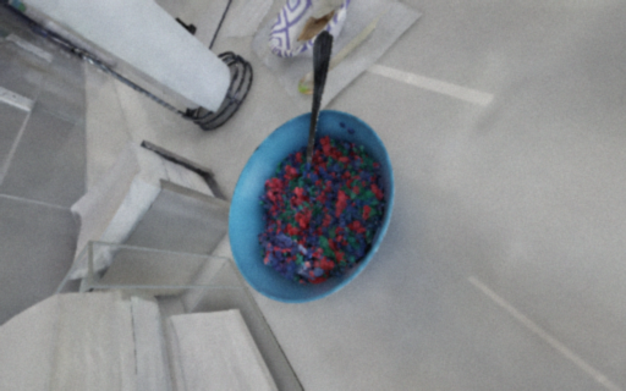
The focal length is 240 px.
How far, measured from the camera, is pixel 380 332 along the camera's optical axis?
0.663ft

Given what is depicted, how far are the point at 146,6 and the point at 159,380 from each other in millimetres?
423

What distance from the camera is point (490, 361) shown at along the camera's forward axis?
0.529 ft

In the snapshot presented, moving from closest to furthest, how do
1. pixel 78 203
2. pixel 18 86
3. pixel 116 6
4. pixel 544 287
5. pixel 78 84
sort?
pixel 544 287 → pixel 116 6 → pixel 78 203 → pixel 18 86 → pixel 78 84

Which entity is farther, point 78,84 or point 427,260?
point 78,84

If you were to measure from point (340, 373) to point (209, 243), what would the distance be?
235mm

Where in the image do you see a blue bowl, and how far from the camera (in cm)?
[280, 142], 26.6 cm

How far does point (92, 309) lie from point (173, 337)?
0.070 m

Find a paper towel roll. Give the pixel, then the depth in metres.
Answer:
[122,34], 0.303 metres

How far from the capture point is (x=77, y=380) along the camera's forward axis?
5.33 inches

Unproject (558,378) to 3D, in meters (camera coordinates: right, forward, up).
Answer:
(0.148, 0.143, -0.110)

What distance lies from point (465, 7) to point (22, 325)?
45.8cm

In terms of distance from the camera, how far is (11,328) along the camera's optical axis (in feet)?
0.489

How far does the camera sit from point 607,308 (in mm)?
142

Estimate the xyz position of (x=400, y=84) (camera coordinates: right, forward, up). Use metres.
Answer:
(0.099, 0.269, 0.125)

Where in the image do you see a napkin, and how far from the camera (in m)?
(89, 218), 0.316 m

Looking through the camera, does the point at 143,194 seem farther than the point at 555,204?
Yes

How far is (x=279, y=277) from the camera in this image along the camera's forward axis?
22.6cm

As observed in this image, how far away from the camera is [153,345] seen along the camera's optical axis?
180 millimetres

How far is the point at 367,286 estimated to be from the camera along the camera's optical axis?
0.220m
